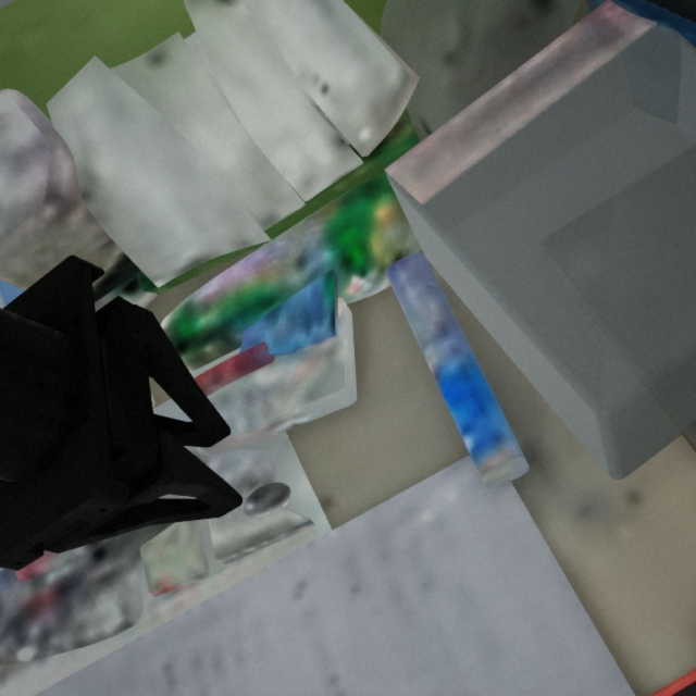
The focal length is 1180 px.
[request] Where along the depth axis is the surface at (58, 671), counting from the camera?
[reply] 49.9 centimetres
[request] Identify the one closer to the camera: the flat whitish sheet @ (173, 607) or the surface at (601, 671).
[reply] The surface at (601, 671)
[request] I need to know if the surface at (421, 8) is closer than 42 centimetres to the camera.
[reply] No
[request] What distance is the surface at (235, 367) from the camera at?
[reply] 52.4 centimetres
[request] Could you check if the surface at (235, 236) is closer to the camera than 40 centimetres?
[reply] No
